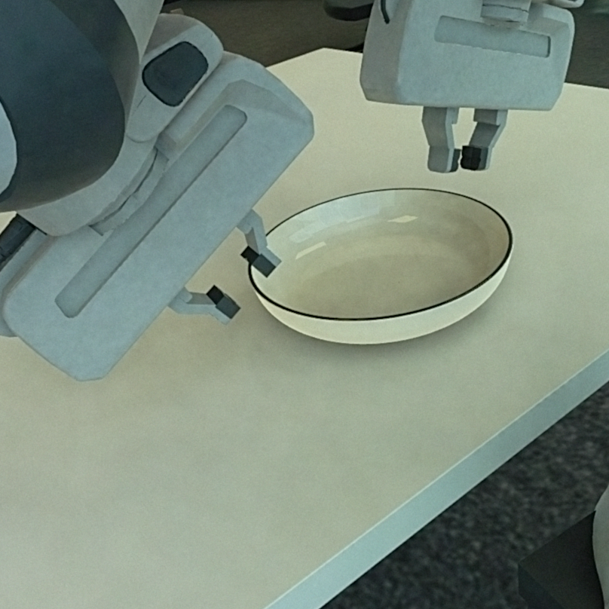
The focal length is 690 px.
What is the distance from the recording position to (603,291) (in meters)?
0.441

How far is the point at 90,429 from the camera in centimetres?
41.7

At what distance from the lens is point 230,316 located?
428mm

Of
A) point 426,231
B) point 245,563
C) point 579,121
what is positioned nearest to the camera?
point 245,563

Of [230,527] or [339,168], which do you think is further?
[339,168]

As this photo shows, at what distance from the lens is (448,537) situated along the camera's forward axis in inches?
46.92

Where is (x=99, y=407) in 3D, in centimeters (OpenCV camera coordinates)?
(-12.8, 6.4, 43.4)

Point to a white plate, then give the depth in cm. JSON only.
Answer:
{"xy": [387, 240], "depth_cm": 53.5}

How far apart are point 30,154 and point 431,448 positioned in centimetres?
24.7

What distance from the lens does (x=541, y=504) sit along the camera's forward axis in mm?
1213

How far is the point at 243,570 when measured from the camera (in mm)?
314

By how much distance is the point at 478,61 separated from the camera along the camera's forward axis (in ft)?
1.504

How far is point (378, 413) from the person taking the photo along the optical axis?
1.260ft

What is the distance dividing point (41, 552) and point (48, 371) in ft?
0.522

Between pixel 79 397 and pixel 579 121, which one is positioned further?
pixel 579 121

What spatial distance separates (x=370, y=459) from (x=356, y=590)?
0.877 metres

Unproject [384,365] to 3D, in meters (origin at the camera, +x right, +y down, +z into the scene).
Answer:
(0.049, 0.037, 0.418)

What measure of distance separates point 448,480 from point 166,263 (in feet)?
0.618
